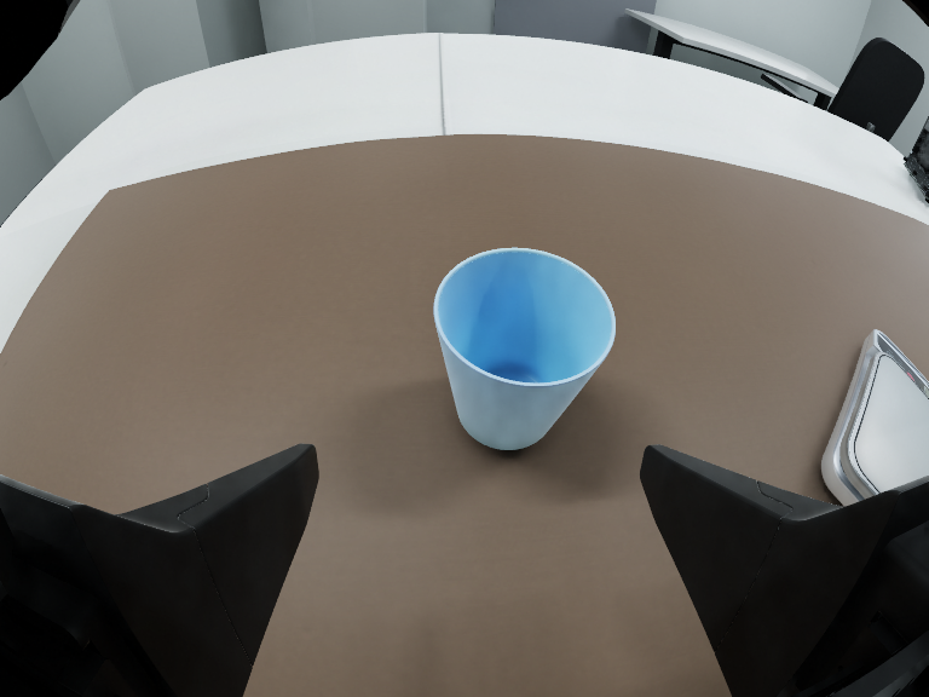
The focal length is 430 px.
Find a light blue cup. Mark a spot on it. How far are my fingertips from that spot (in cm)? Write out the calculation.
Where the fingertips would meet: at (484, 469), depth ≈ 10.8 cm
Light blue cup: at (498, 367), depth ≈ 25.2 cm
Ahead = object depth − fingertip depth = 25.2 − 10.8 = 14.4 cm
Right of the fingertips ≈ 1.5 cm
Down from the fingertips ≈ -2.0 cm
Distance = √(ahead² + right² + down²) = √(14.4² + 1.5² + (-2.0)²) = 14.6 cm
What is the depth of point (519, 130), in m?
0.474
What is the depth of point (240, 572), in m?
0.065
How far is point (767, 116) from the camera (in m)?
0.673
